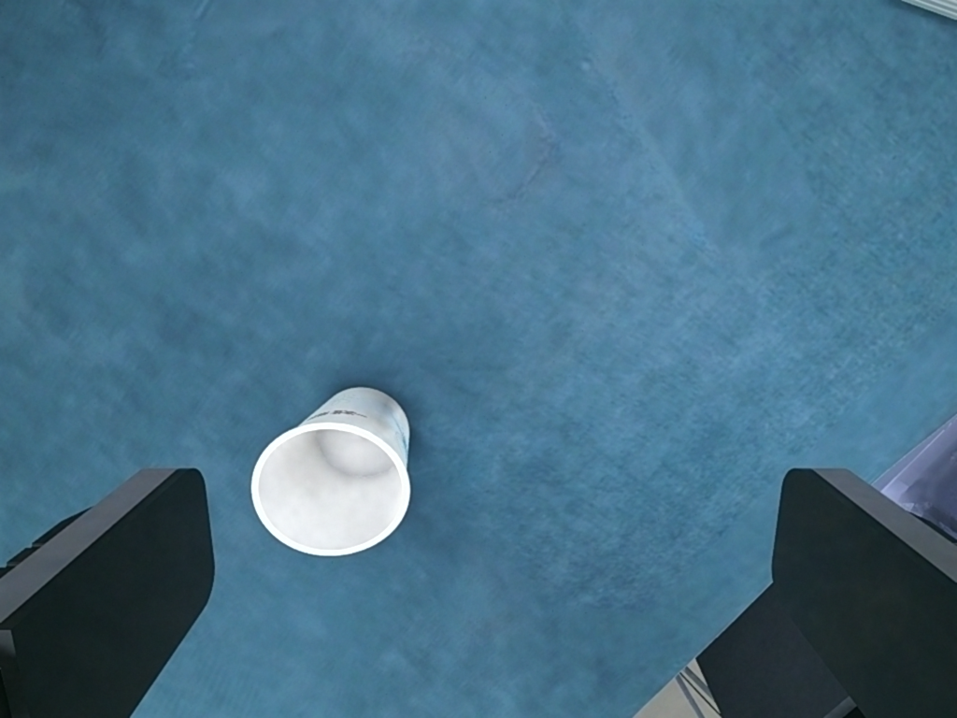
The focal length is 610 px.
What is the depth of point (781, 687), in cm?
44.9
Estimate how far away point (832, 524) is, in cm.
7.7
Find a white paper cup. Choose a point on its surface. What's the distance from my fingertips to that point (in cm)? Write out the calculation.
Where the fingertips would meet: at (492, 507), depth ≈ 9.7 cm
White paper cup: at (347, 472), depth ≈ 36.3 cm
Forward = object depth - fingertip depth = 36.3 - 9.7 = 26.6 cm
Right of the fingertips ≈ -8.1 cm
Down from the fingertips ≈ 4.4 cm
Distance = √(forward² + right² + down²) = √(26.6² + (-8.1)² + 4.4²) = 28.2 cm
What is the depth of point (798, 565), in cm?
8.5
